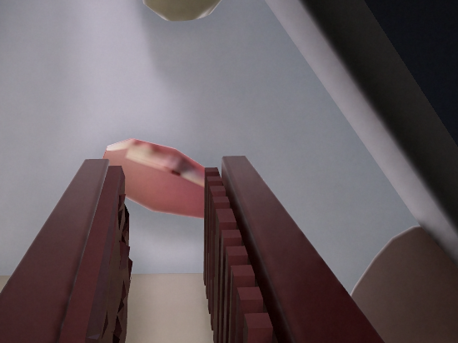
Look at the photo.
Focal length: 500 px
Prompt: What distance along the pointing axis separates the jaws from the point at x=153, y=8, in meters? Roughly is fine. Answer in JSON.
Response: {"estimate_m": 0.01}

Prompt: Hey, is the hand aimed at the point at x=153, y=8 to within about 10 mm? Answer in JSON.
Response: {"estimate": false}

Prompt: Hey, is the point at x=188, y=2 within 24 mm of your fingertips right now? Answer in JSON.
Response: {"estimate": false}

